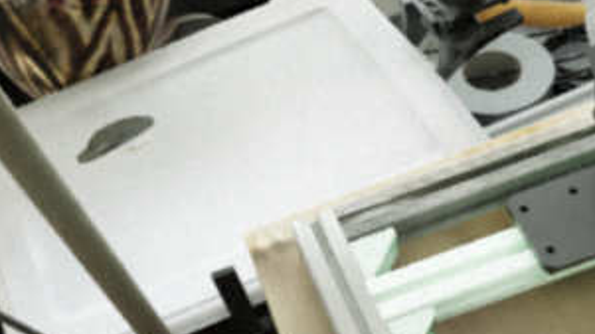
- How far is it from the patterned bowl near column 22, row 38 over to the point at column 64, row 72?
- 69 mm.
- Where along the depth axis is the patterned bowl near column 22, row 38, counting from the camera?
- 961 mm.
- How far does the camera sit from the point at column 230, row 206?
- 864 mm.
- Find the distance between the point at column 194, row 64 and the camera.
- 1006 mm.
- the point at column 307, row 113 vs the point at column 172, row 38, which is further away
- The point at column 172, row 38.
